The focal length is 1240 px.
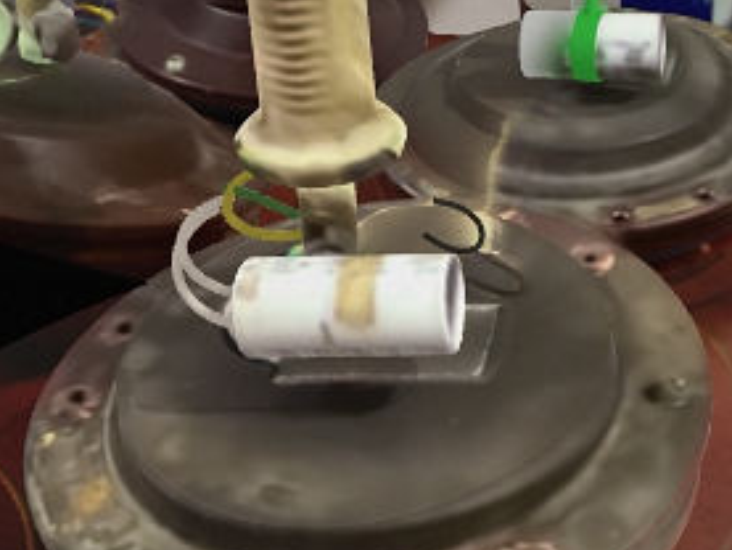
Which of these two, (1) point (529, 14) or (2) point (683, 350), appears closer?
(2) point (683, 350)

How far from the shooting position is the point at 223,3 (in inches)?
26.23

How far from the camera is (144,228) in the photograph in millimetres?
498

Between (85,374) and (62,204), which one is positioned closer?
(85,374)

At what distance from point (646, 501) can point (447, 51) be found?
0.37m

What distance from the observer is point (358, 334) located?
0.34m

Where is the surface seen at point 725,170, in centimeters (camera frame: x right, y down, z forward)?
(15.8, -4.6, 53.0)

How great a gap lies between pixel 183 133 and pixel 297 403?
0.22 meters

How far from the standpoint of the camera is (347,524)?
0.34 m

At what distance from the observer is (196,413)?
37.8cm

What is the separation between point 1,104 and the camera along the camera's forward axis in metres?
0.52

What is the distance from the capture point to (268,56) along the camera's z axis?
1.059 ft

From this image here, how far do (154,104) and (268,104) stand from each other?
245 mm

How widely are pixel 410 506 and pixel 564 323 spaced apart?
0.09m

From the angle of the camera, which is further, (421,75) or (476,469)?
(421,75)

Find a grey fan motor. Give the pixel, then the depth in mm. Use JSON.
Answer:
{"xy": [183, 440], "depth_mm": 370}

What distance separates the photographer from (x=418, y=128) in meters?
0.58

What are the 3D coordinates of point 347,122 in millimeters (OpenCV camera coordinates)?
(-5, -40, 331)
